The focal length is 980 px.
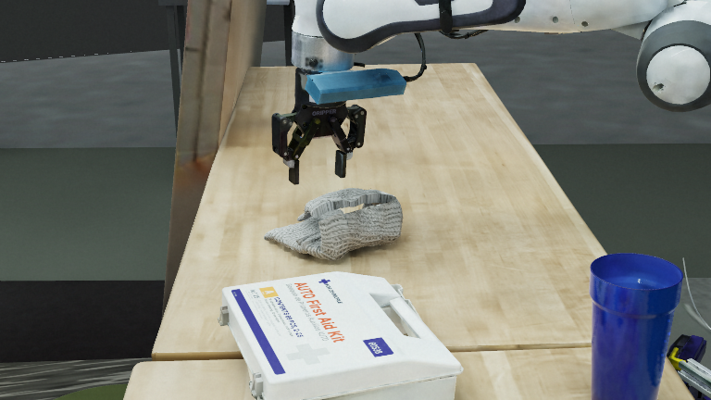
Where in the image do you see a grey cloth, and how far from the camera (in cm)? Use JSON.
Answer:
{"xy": [345, 230], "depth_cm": 134.3}

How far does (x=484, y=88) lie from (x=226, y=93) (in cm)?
67.7

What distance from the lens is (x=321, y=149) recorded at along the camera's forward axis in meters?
1.859

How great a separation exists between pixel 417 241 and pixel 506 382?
405 mm

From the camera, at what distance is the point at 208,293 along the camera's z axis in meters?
1.270

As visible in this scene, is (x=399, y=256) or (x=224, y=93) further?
(x=224, y=93)

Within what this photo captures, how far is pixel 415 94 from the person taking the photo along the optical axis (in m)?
2.248

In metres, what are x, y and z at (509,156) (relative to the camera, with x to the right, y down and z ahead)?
(0.282, -0.079, 1.801)

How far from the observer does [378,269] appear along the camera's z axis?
4.379 feet

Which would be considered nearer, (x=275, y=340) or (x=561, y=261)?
(x=275, y=340)

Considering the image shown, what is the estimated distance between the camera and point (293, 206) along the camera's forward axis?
1.573 m

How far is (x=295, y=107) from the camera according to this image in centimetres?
138.2

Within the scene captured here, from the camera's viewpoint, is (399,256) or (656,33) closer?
(656,33)

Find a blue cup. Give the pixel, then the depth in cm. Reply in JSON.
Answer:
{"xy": [623, 300], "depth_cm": 92.9}

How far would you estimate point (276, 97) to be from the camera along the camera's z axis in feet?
7.347

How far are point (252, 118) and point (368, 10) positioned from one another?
917 millimetres

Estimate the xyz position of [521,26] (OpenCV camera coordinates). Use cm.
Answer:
(19.8, -20.7, 117.5)

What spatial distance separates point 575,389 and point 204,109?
102.6 centimetres

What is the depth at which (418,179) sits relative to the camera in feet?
5.543
